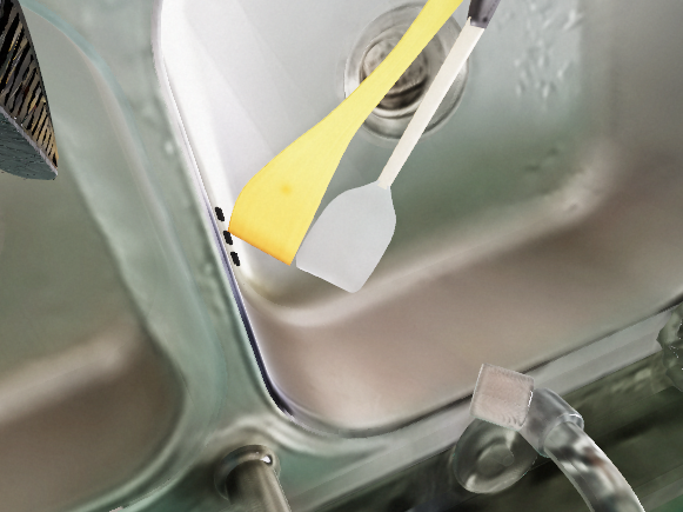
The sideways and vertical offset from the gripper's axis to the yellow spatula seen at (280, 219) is 0.018 metres to the right and 0.117 metres up.
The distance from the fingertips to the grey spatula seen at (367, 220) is 0.409 metres.
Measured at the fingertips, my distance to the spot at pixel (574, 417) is 0.230 metres.
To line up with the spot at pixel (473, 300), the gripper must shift right.
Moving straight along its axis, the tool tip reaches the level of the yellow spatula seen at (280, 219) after 0.341 metres.
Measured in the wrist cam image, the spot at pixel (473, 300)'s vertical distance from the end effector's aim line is 0.056 metres up.
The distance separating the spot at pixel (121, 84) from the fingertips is 0.174 metres.
